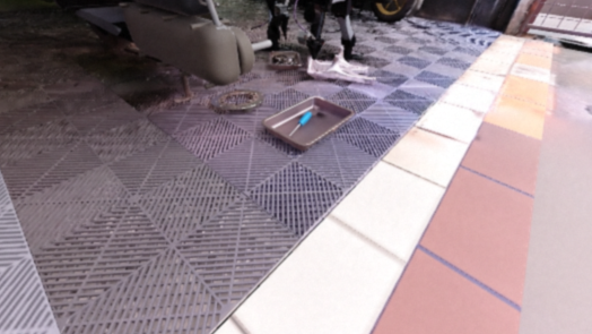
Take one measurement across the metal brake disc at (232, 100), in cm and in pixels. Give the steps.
True span ≈ 22.8 cm
Edge pixels: (211, 103), (265, 96)
Span in pixels = √((265 - 211)² + (103 - 96)²) = 54 px
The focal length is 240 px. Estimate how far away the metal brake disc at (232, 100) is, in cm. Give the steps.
Depth = focal length · true span / span in pixels = 240 · 22.8 / 54 = 101.3 cm
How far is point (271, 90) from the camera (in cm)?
115.9
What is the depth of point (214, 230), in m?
0.562
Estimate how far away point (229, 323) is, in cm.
44.3
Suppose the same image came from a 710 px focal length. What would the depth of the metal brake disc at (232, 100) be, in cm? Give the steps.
Depth = focal length · true span / span in pixels = 710 · 22.8 / 54 = 299.8 cm
